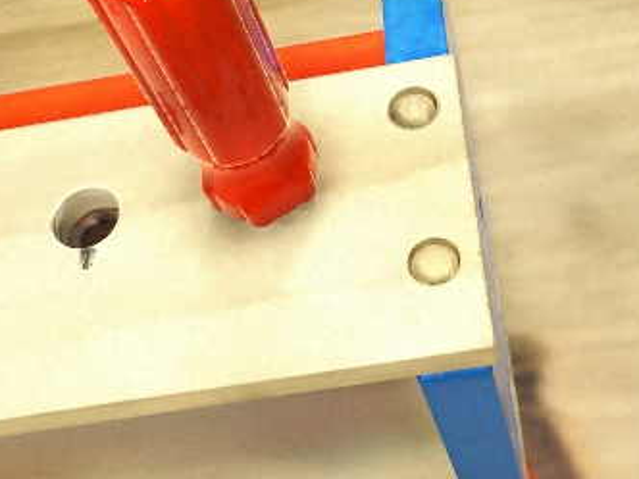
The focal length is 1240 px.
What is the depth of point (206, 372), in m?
0.243
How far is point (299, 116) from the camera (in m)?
0.272
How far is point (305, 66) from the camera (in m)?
0.342
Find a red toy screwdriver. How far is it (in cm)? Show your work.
Pixel: (176, 41)
Endpoints: (140, 88), (265, 26)
Size in pixels = sqrt((265 - 140)^2 + (88 - 26)^2) = 140 px
Actual size: about 2.5 cm
Distance from the camera = focal length * actual size / size in pixels = 1240 * 2.5 / 140 = 22.1 cm
